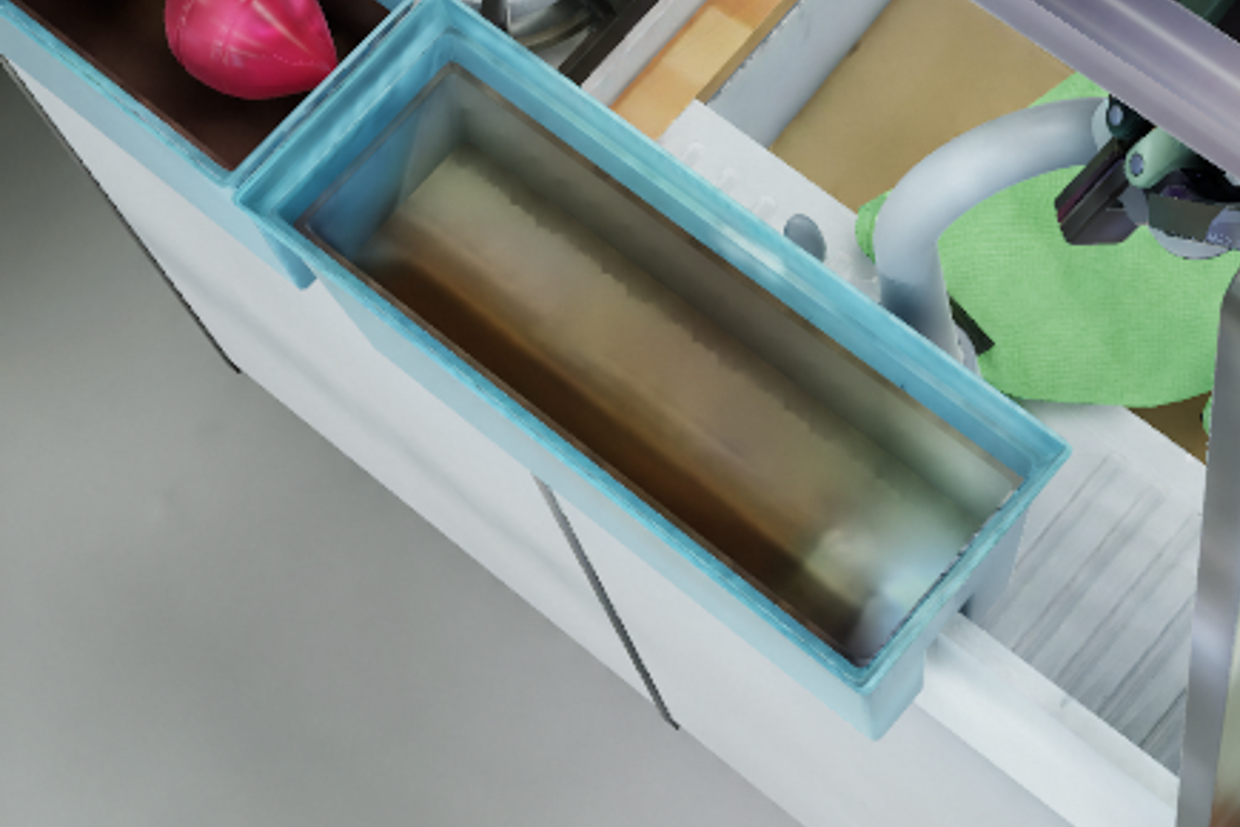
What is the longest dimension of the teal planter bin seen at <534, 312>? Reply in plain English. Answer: Roughly 26.8 centimeters at its longest.
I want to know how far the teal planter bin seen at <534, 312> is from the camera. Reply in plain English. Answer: It's 95.7 centimeters away.
